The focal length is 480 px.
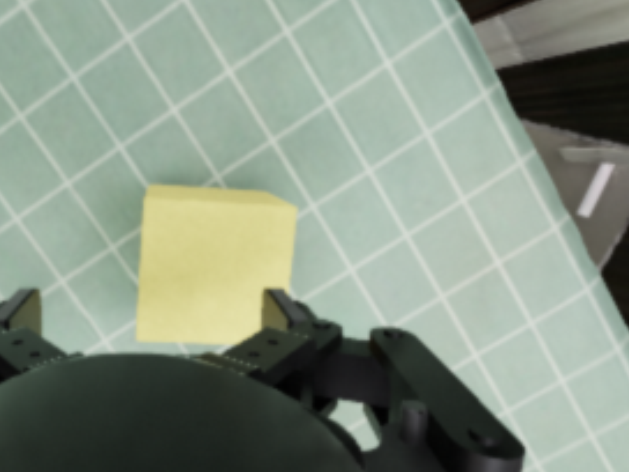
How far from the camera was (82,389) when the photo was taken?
0.155 feet

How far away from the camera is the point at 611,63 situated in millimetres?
576

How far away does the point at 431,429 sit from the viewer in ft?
0.348

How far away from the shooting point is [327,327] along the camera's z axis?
0.144 m

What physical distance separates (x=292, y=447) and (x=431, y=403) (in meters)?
0.064

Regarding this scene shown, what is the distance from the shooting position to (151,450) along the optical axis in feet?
0.130

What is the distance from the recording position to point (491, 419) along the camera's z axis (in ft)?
0.353

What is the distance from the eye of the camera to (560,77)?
25.34 inches

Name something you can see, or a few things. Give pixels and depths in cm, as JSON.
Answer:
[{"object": "yellow cube", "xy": [183, 288], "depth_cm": 22.0}]

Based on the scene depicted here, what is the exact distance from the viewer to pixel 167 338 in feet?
0.727

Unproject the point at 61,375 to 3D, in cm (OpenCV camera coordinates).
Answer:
(-3.1, 1.7, 5.0)

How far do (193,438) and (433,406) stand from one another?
0.075 m

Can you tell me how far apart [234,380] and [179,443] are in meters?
0.017

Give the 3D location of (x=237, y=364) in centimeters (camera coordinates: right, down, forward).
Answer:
(-1.8, 2.7, 9.8)
